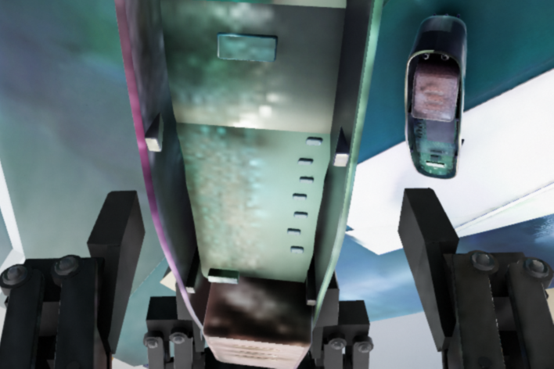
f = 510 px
is point column 519, row 127 on the gripper's right side
Reply YES or NO.
=> YES
is point column 455, row 30 on the gripper's right side
Reply YES or NO.
=> YES
is point column 428, row 125 on the gripper's right side
Reply YES or NO.
=> YES
